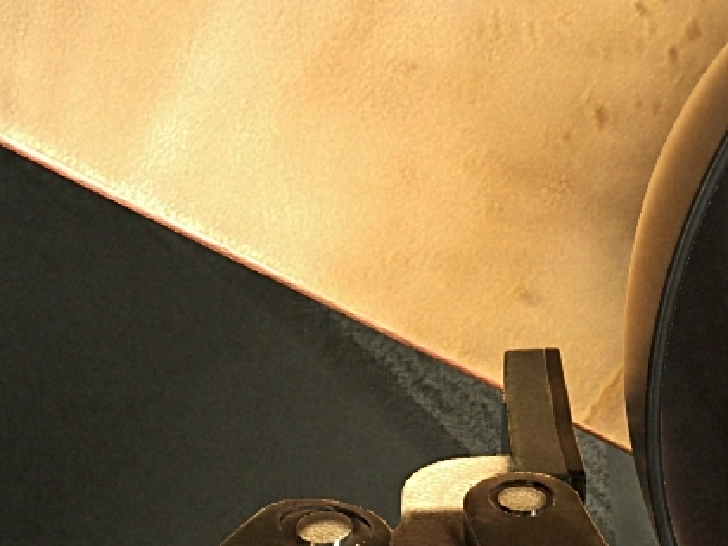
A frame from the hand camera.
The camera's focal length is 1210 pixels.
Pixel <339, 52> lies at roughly 21.8 centimeters from the camera.
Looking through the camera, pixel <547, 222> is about 23.4 centimeters away.
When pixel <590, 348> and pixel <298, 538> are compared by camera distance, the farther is pixel <590, 348>.
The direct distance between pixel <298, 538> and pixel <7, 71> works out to 13.1 centimeters.
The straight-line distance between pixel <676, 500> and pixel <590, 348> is 3.8 centimeters.
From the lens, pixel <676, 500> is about 21.9 centimeters away.
